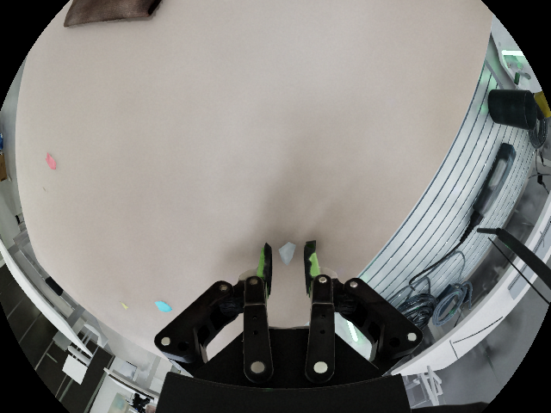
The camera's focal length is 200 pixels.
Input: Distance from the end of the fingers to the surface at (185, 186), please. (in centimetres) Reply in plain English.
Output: The separation between the fingertips and the surface at (185, 186) measures 10.0 centimetres.
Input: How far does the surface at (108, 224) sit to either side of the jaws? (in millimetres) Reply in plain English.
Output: Laterally, the surface at (108, 224) lies away from the gripper tips by 199 millimetres left.
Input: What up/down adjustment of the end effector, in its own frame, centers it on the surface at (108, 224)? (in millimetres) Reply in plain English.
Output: In gripper coordinates, the vertical correction needed to align with the surface at (108, 224) is 15 millimetres up.
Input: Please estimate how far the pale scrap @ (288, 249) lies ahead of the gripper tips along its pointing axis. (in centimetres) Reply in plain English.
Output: In the pointing direction, the distance still to close between the jaws and the pale scrap @ (288, 249) is 0.7 centimetres.
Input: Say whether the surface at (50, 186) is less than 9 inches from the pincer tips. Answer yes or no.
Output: no
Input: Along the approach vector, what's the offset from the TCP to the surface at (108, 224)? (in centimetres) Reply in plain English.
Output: The along-axis distance from the fingertips to the surface at (108, 224) works out to 0.9 centimetres.
